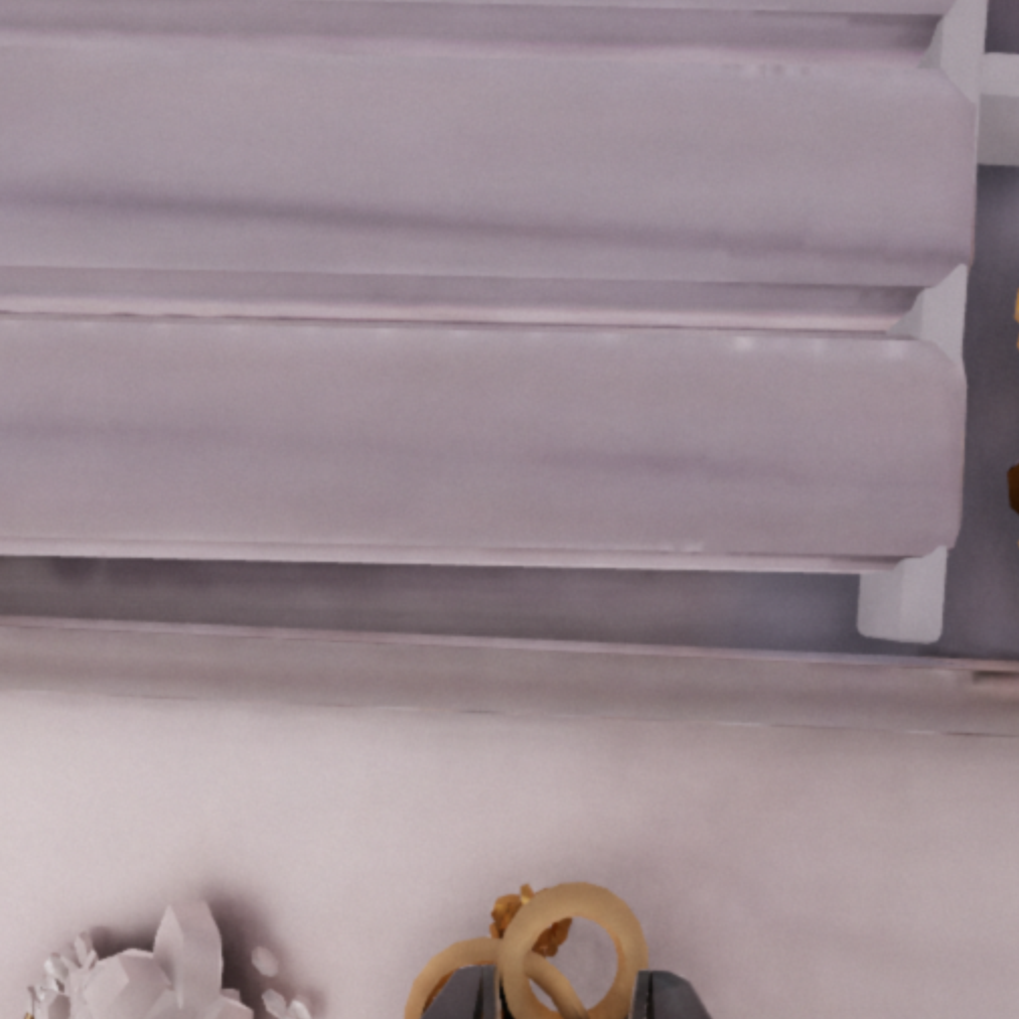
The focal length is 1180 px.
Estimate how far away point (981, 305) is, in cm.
11.2
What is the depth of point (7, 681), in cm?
9.1
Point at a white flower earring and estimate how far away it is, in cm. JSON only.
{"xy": [109, 1017], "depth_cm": 11.0}
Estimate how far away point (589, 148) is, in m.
0.096
